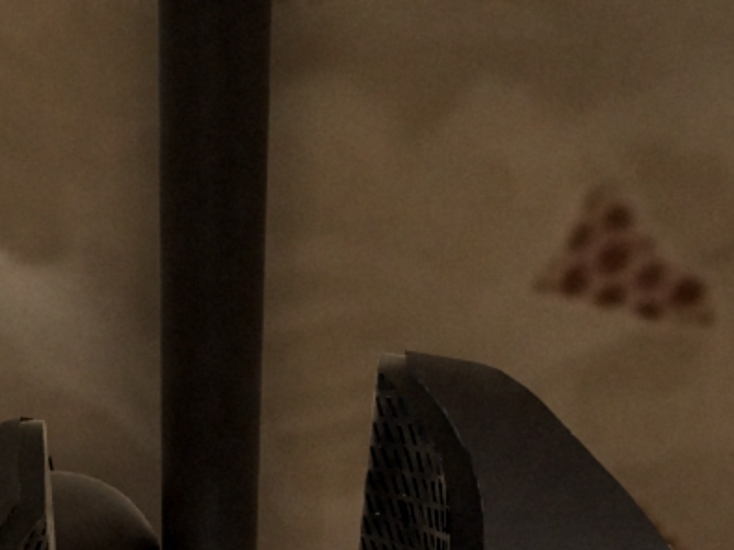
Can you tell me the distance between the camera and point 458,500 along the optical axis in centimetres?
8.9

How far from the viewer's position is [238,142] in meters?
0.135

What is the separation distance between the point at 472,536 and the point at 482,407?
0.012 meters

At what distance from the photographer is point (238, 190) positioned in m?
0.138

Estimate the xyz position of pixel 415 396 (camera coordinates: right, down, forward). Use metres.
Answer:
(0.004, 0.010, 0.097)

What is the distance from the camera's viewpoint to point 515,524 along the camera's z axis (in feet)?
0.288

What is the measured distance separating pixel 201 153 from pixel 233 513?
2.04 inches

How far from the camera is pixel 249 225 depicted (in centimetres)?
14.1

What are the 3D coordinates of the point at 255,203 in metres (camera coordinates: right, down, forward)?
(-0.014, -0.009, 0.141)

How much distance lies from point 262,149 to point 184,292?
0.021 m

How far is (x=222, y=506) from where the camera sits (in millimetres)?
155

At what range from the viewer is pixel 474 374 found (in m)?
0.101

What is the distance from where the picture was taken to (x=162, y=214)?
141 mm

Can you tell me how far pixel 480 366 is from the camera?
0.103 meters

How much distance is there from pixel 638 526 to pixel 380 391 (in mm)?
23

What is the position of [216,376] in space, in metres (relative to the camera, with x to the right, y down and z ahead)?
(-0.019, 0.013, 0.147)
